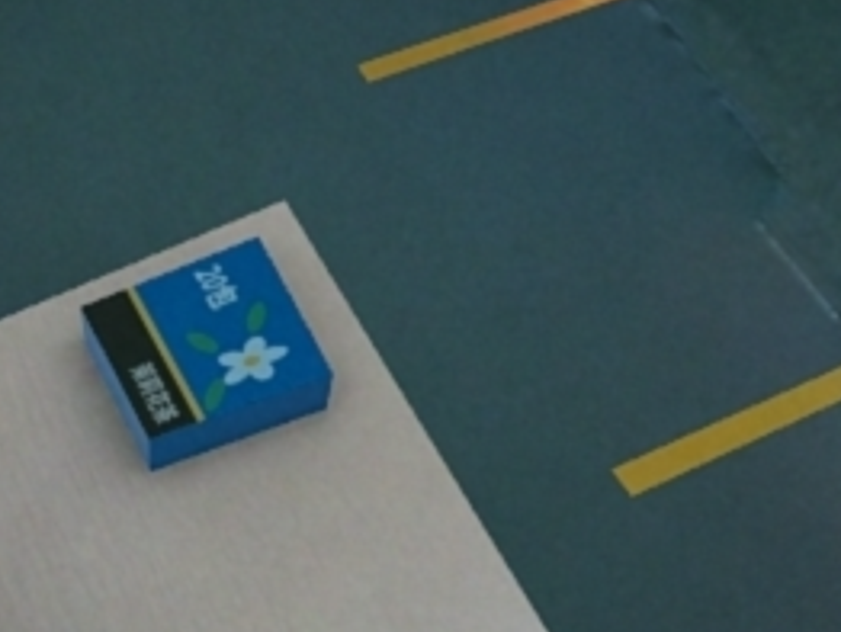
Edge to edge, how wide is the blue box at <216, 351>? Around 14.6 cm
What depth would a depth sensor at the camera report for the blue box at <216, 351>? Around 91.9 cm
